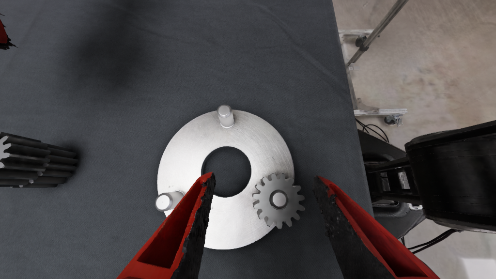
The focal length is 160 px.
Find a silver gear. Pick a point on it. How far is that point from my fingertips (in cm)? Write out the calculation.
Where the fingertips would meet: at (265, 183), depth ≈ 10.3 cm
Silver gear: at (292, 195), depth ≈ 12.7 cm
Forward = object depth - fingertip depth = 12.7 - 10.3 = 2.4 cm
Right of the fingertips ≈ 2.5 cm
Down from the fingertips ≈ 1.7 cm
Distance = √(forward² + right² + down²) = √(2.4² + 2.5² + 1.7²) = 3.9 cm
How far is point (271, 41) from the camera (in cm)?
21.8
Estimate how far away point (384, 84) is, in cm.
124.9
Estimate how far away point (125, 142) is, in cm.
17.6
